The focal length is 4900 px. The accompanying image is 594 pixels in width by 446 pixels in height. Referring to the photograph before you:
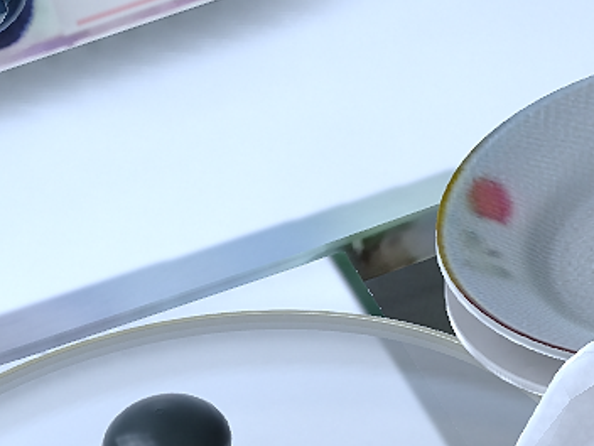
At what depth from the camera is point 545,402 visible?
159.2cm

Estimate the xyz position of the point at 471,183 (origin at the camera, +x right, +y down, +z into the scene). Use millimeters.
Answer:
(65, -15, 1810)

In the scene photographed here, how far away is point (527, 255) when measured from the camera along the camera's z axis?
179.1 centimetres

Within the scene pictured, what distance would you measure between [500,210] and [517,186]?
16 millimetres

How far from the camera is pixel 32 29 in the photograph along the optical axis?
2110 mm

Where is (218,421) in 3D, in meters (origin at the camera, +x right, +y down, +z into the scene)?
(-0.029, 0.073, 1.807)

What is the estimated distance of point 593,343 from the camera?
161.2 cm

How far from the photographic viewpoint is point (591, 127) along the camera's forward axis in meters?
1.839

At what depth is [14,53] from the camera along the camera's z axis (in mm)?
2107

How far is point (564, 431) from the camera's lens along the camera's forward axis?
1592 mm

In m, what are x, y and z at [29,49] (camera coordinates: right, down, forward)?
(-0.115, -0.074, 2.109)

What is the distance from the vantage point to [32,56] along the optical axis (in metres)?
2.110

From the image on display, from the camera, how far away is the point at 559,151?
1832 millimetres
